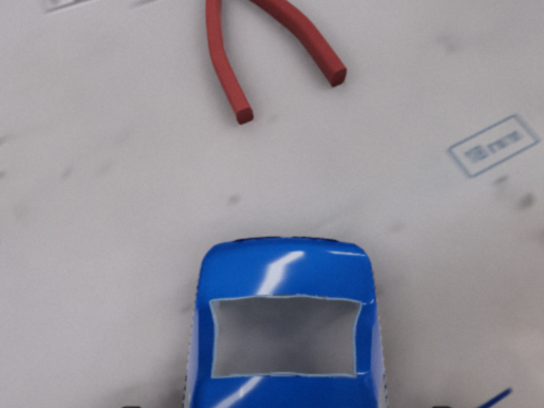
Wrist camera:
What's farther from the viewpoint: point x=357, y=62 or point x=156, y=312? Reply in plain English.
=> Of point x=357, y=62 and point x=156, y=312, the one farther from the camera is point x=357, y=62.
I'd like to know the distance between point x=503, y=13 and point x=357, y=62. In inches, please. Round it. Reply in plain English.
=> A straight line from point x=503, y=13 to point x=357, y=62 would be 3 inches long.
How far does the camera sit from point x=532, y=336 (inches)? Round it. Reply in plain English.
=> Point x=532, y=336 is at a depth of 3 inches.
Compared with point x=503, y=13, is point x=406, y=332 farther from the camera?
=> no
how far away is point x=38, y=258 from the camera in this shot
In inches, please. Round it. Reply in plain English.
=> The z-distance from the camera to point x=38, y=258 is 4 inches.
